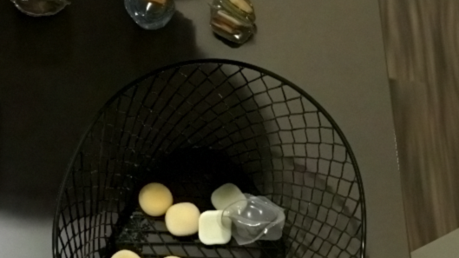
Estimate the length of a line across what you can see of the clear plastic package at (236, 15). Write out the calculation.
Physical span ≈ 3.7 cm
Edge pixels: (209, 15), (254, 15)
Span in pixels = 254 - 209 = 45 px
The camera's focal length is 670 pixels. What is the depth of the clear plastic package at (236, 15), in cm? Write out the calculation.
Depth = focal length * physical span / span in pixels = 670 * 3.7 / 45 = 55.1 cm
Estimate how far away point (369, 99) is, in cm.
54.6
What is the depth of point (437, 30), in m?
1.75
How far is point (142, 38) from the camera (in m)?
0.54
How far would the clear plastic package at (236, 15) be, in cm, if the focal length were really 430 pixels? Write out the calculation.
Depth = focal length * physical span / span in pixels = 430 * 3.7 / 45 = 35.4 cm
